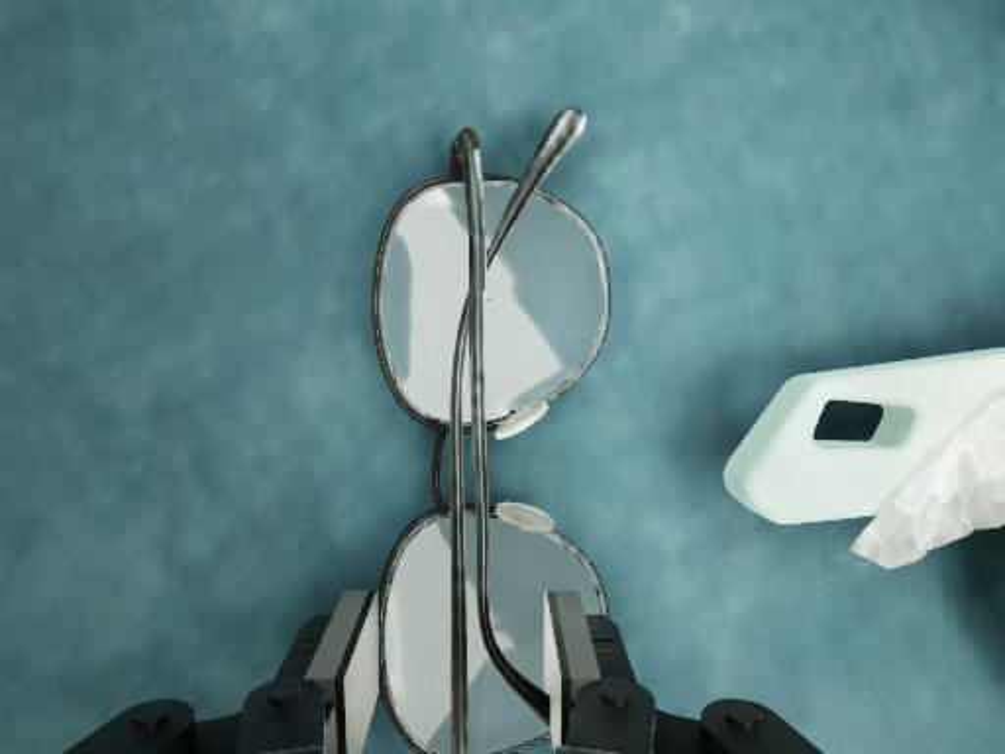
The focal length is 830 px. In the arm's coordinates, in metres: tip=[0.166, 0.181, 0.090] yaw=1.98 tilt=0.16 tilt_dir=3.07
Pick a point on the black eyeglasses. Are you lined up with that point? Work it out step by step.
Black eyeglasses: at (444, 619)
Spot straight below the gripper: (460, 632)
Error right in the picture ≈ -0.004 m
Error up in the picture ≈ 0.003 m
Picture right, in the arm's axes = (cos(yaw), sin(yaw)) = (cos(1.98), sin(1.98)) = (-0.398, 0.917)
Picture up, in the arm's axes = (-sin(yaw), cos(yaw)) = (-0.917, -0.398)
Move = error right · picture right + error up · picture up = -0.004 · (-0.398, 0.917) + 0.003 · (-0.917, -0.398) = (-0.001, -0.005) m
Target = tip + move = (0.166, 0.181) + (-0.001, -0.005) = (0.165, 0.176) m
Length of the move = √((-0.001)² + (-0.005)²) = 0.005 m
Lined up (within 0.02 m)? 0.005 < 0.02, so yes
